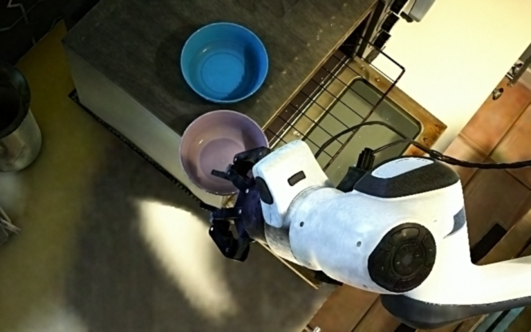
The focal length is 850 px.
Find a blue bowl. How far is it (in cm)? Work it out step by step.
Position in the image: (214, 67)
Edge pixels: (194, 32), (254, 92)
Apparent size = √((254 - 194)² + (92 - 32)²) = 85 px
True size ≈ 11.5 cm
Distance from the camera = focal length × true size / apparent size = 850 × 11.5 / 85 = 115.0 cm
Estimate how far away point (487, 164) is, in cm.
107.0
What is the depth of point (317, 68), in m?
1.199
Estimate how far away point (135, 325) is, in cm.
131.5
